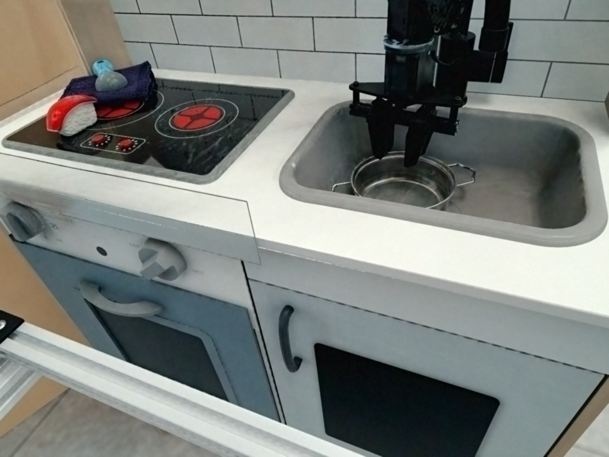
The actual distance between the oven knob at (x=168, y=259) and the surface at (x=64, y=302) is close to 12 inches.
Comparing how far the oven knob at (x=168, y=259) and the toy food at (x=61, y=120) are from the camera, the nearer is the oven knob.
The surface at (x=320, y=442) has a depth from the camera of 8 inches.
